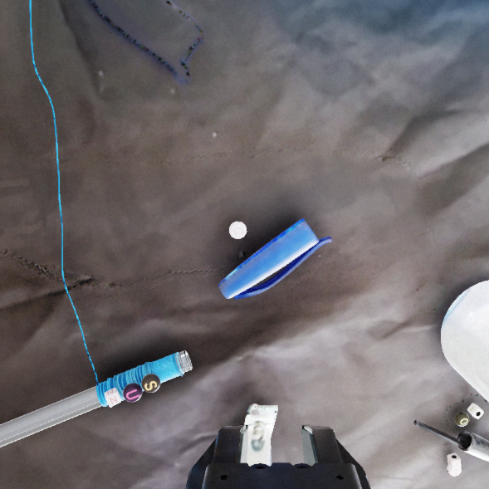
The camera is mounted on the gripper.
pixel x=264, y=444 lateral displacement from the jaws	Left: 0.4 cm
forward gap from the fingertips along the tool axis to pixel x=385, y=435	3.9 cm
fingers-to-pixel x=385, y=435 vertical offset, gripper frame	Down: 2.2 cm
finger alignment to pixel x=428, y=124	Right: 6.2 cm; up: 12.1 cm
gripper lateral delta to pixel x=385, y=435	Right: 5.3 cm
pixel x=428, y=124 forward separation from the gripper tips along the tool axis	1.5 cm
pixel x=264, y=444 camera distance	20.8 cm
